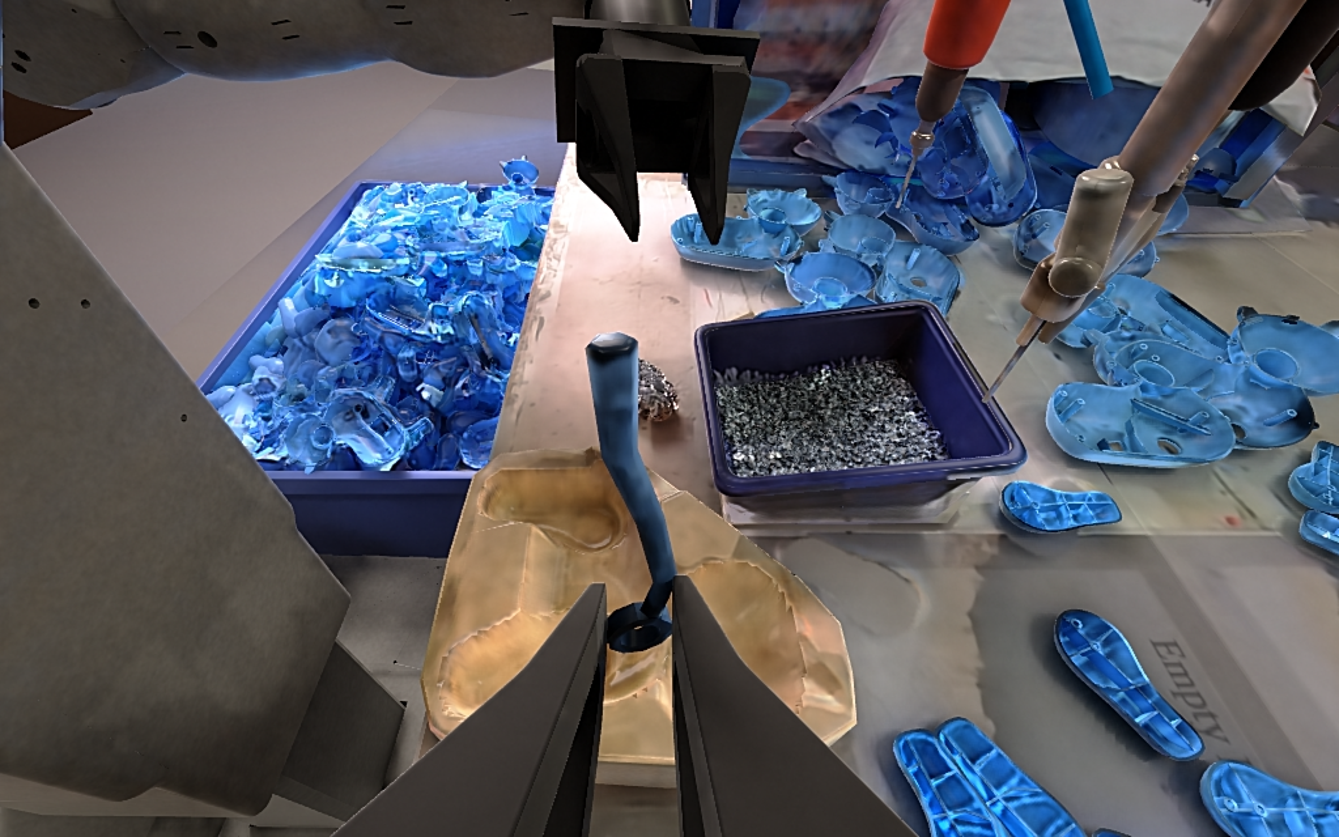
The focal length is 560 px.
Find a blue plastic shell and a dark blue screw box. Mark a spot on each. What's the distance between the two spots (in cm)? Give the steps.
Blue plastic shell: at (1092, 428), depth ≈ 40.9 cm
Dark blue screw box: at (828, 332), depth ≈ 39.0 cm
Offset across the image ≈ 21.0 cm
Depth offset = 40.9 - 39.0 = 1.9 cm
Straight-line distance = √(offset across the image² + depth offset²) = √(21.0² + 1.9²) = 21.1 cm
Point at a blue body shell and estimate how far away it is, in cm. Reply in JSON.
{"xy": [777, 219], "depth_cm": 56.9}
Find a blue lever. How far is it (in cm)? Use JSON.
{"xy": [617, 368], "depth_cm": 6.9}
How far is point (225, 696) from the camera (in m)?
0.35
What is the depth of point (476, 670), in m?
0.26
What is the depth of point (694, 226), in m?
0.56
